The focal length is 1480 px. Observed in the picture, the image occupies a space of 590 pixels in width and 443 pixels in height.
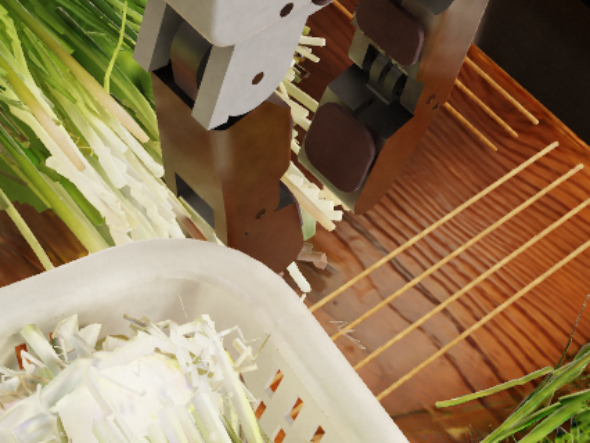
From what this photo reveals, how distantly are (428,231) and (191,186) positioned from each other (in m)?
0.17

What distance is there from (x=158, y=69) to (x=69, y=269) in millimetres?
70

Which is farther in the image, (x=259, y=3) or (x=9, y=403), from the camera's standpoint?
(x=9, y=403)

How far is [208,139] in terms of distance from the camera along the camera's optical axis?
458 millimetres

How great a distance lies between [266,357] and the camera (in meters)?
0.47

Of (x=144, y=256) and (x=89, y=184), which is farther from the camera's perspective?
(x=89, y=184)

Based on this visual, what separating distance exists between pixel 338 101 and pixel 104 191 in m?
0.10

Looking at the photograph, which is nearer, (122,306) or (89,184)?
(122,306)

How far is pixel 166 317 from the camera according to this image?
1.602 feet

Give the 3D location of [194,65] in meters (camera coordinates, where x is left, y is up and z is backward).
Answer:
(0.030, 0.046, -0.437)

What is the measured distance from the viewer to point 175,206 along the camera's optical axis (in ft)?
2.03

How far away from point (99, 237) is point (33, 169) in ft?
0.17

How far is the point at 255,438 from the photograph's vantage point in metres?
0.44

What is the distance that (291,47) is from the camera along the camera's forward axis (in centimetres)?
44.2

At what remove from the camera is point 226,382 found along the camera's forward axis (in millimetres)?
454

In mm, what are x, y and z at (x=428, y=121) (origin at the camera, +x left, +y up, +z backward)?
(-51, 39, -567)

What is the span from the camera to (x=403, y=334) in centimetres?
61.4

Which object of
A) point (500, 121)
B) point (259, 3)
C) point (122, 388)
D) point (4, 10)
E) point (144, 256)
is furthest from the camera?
point (500, 121)

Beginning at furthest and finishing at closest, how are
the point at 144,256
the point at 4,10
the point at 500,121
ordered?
the point at 500,121, the point at 4,10, the point at 144,256

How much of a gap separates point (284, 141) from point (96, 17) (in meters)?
0.19

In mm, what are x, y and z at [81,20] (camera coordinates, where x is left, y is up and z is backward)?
(93, 87, -641)

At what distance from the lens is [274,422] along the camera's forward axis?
18.84 inches

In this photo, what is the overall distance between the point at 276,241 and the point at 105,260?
0.282ft
